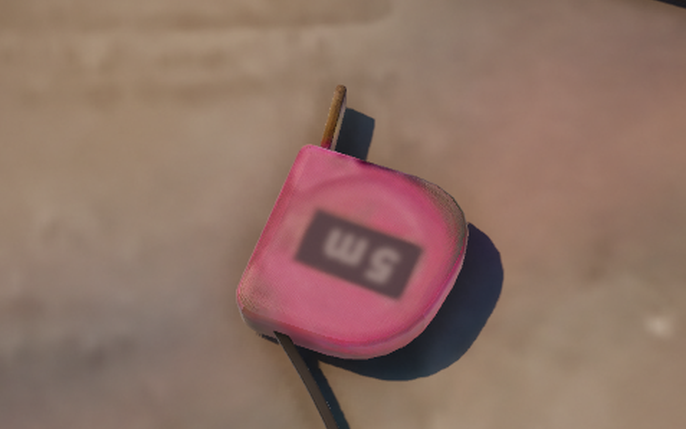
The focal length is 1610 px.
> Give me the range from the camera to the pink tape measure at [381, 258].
about 21.4 in
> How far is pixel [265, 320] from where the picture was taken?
about 21.4 in
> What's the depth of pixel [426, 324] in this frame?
about 22.0 in
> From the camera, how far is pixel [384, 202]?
about 21.7 in
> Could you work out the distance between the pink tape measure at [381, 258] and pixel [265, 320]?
about 1.8 in
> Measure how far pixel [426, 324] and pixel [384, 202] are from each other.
about 1.8 in
